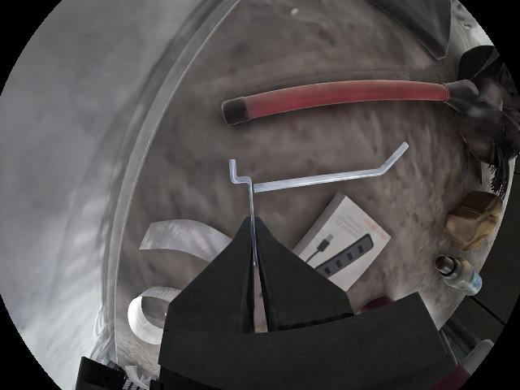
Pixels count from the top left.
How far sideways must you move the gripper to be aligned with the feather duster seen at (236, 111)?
left: 0.8 centimetres

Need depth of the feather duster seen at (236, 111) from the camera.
around 10.9 centimetres

